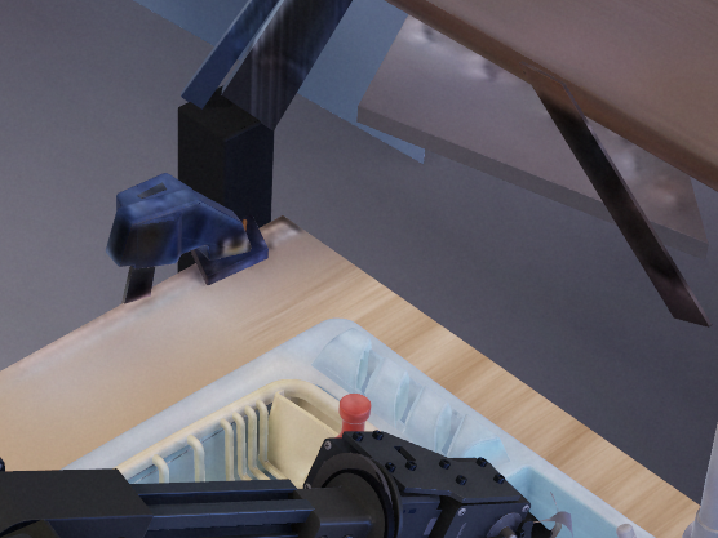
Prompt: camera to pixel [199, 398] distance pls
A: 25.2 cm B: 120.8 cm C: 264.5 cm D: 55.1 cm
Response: B

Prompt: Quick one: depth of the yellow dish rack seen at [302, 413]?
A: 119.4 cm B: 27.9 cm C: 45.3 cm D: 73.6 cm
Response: A

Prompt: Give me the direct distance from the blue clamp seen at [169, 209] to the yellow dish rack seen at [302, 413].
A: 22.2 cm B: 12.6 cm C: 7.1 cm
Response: A

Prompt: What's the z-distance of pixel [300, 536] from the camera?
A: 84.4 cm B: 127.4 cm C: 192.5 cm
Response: A

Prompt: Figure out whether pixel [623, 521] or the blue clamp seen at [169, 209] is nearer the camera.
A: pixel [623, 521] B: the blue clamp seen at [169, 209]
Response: A

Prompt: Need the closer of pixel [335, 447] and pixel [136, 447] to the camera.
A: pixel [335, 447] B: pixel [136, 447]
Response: A

